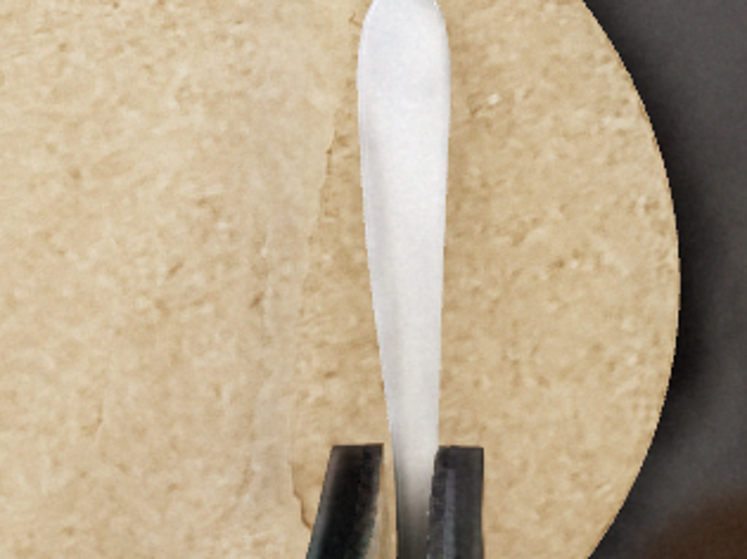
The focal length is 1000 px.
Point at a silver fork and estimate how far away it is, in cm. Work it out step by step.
Position in the image: (411, 214)
Endpoints: (369, 281), (443, 281)
Apparent size = 443 − 369 = 74 px
Actual size ≈ 1.1 cm
Depth = focal length × actual size / apparent size = 1000 × 1.1 / 74 = 14.9 cm
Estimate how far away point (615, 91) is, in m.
0.197
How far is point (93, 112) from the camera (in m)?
0.195
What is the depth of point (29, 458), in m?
0.196
